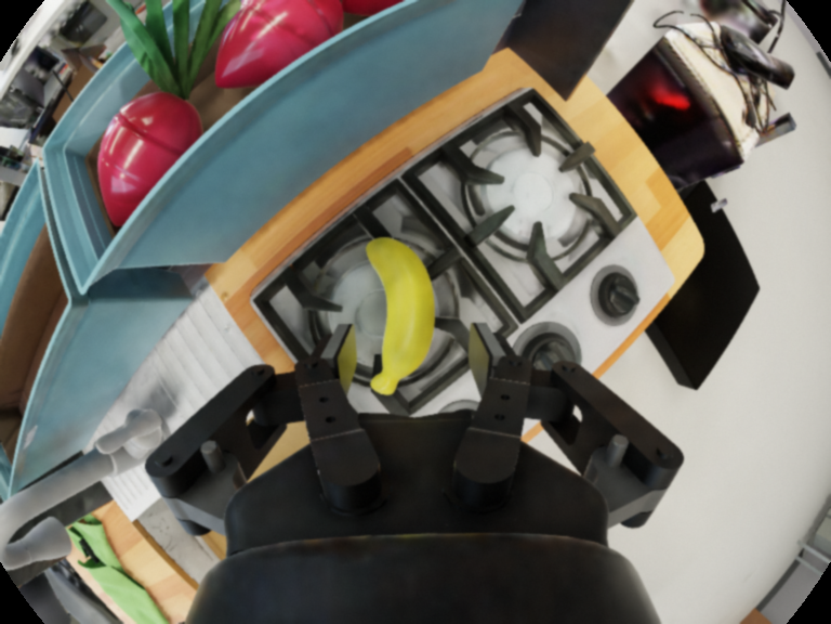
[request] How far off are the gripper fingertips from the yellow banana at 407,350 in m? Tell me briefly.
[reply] Around 0.031 m, I'd say.
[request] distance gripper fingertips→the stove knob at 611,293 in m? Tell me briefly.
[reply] I estimate 0.165 m.
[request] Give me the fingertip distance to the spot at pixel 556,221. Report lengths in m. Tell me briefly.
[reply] 0.150 m.
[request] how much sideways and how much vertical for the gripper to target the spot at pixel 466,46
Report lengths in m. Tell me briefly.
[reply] 0.032 m right and 0.160 m up.
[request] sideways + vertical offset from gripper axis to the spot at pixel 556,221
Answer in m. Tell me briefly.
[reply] The gripper should go 0.107 m right and 0.053 m up.
